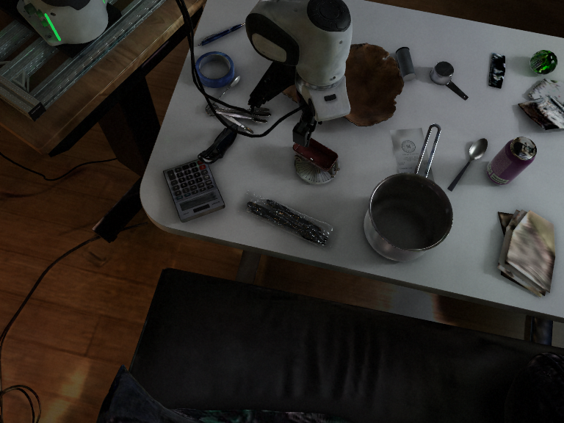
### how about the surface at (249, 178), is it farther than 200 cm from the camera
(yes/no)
no

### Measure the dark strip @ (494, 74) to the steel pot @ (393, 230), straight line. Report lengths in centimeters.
Best guess: 52.3 cm.

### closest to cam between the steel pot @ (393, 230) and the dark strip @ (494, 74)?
That's the steel pot.

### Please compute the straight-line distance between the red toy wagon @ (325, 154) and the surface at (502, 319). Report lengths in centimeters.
Just about 107.7 cm.

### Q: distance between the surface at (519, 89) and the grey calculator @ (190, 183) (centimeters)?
It's about 86.0 cm.

